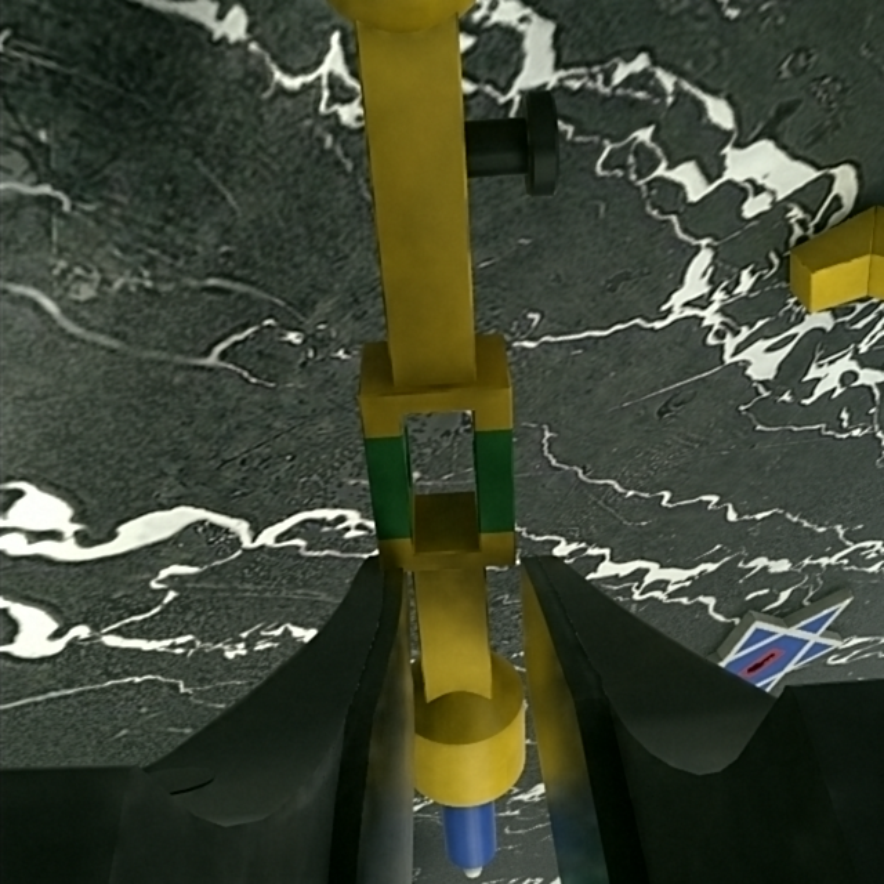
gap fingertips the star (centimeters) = 38
